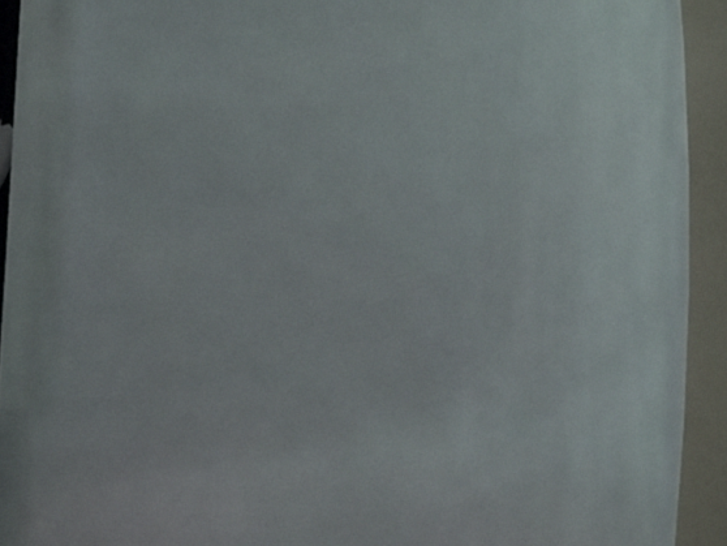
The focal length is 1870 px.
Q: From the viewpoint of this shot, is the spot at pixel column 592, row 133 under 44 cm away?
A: Yes.
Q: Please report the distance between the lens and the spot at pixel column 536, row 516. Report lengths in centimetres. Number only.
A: 19.3
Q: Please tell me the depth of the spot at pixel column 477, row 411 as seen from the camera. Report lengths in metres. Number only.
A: 0.196
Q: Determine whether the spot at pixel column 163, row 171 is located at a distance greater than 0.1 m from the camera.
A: Yes.
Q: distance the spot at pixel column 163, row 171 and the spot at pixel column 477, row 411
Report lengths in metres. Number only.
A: 0.043
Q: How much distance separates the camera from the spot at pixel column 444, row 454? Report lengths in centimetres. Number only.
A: 19.4
